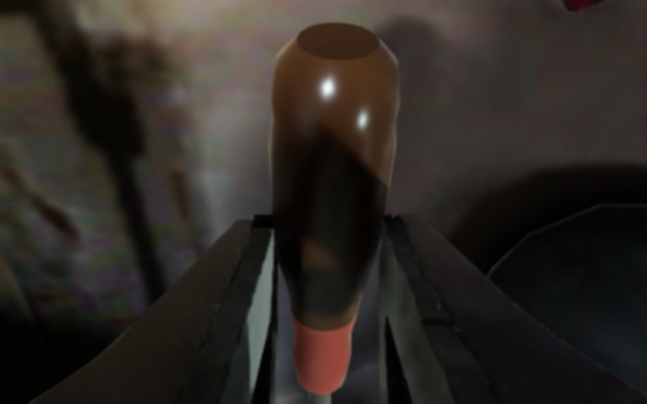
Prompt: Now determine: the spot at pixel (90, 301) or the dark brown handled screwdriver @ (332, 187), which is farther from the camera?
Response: spot at pixel (90, 301)

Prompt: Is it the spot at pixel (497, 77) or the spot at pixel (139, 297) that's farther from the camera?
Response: spot at pixel (139, 297)

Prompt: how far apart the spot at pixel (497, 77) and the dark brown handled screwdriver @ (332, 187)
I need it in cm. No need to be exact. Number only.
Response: 6

